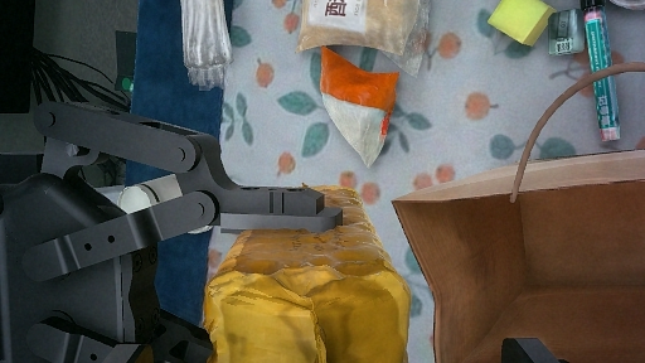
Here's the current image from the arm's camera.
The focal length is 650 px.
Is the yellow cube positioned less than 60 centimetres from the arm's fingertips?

yes

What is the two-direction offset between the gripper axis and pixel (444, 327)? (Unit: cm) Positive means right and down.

6.7, 6.4

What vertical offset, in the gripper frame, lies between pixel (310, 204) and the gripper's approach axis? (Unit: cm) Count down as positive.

-2.8

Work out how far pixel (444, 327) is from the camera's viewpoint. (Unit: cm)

36.3

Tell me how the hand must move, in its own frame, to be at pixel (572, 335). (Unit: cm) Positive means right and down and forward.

14.8, 7.8, 23.0

